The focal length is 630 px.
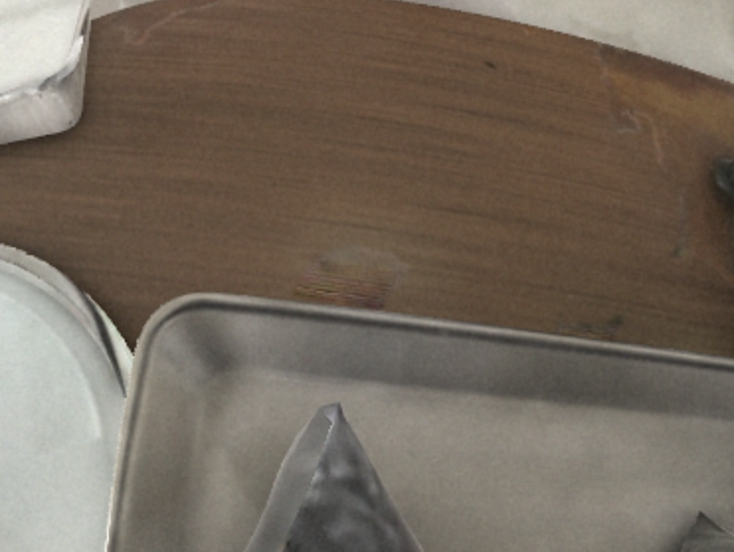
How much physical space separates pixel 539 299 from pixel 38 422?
0.314 meters

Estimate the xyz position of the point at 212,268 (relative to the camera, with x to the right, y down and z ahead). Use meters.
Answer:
(-0.096, -0.006, 0.383)

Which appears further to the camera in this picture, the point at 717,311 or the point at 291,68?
the point at 291,68

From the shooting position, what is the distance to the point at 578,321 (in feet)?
1.279

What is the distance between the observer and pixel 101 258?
0.380 meters

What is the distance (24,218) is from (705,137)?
54.7 centimetres

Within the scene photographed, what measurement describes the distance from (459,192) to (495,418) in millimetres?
224

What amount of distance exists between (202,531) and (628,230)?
0.358 meters

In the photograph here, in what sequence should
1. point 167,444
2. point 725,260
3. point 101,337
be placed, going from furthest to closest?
1. point 725,260
2. point 101,337
3. point 167,444

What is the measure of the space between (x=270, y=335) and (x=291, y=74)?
0.980 ft

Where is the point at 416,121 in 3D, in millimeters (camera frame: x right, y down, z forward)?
(36, -115, 458)

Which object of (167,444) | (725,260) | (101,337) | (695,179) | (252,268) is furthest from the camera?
(695,179)

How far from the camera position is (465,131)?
1.503ft

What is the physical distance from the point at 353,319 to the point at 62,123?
0.314 meters

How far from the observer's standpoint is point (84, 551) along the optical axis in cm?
28.8

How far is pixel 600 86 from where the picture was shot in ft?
1.657

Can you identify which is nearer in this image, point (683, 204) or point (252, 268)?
point (252, 268)

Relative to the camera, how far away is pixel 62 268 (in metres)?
0.374

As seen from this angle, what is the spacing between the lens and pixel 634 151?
0.471 m

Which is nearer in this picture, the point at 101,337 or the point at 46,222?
the point at 101,337

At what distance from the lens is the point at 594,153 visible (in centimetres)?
46.4

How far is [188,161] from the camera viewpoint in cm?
42.2

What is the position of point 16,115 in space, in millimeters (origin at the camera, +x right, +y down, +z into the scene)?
(-246, -119, 391)
